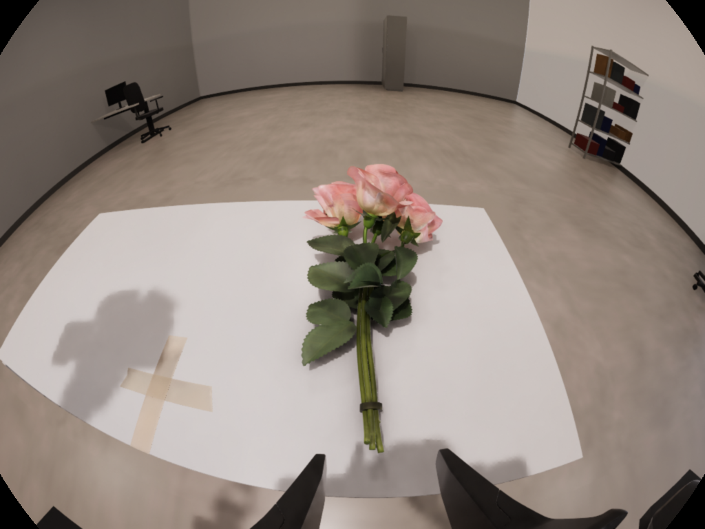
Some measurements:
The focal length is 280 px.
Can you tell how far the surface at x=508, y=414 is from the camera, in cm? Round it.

About 20 centimeters from the camera.

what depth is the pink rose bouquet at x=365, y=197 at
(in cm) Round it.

29 centimeters or so.

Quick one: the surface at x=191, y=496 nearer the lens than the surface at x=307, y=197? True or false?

True.

